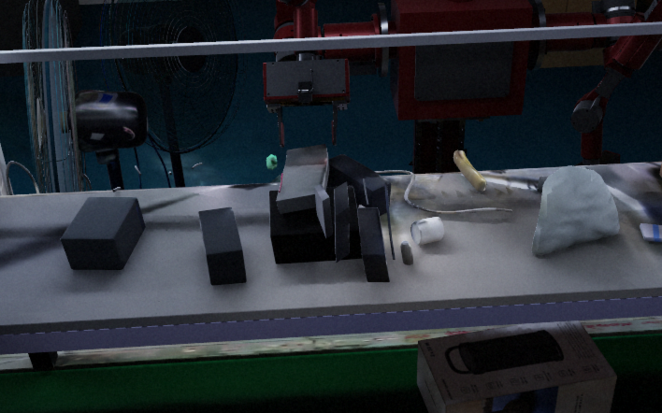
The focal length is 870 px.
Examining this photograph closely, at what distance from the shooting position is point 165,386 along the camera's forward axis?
191.2 cm

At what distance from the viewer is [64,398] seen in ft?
6.20

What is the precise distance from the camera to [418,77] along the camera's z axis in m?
2.04

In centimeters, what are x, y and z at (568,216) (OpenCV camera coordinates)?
(39.2, 1.6, 143.3)

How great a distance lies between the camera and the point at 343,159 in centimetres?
165.5

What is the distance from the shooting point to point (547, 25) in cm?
205.0

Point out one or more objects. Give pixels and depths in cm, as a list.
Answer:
- flat pack (658, 234): 151.0 cm
- crumpled bag (585, 211): 144.1 cm
- flat box (297, 168): 157.5 cm
- dark grey block (101, 219): 149.4 cm

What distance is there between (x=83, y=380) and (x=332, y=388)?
553 mm

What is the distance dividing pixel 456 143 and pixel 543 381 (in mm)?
911

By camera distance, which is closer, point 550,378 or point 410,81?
point 550,378

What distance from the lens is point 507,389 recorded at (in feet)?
5.57

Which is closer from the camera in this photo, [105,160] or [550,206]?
[550,206]

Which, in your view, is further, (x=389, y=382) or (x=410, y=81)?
(x=410, y=81)

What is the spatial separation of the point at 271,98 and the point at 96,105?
34.42 inches

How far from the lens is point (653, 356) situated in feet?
6.38

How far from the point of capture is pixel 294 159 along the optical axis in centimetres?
161.6

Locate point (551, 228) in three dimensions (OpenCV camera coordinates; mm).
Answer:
(363, 36, 1435)

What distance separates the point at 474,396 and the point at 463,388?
0.098ft
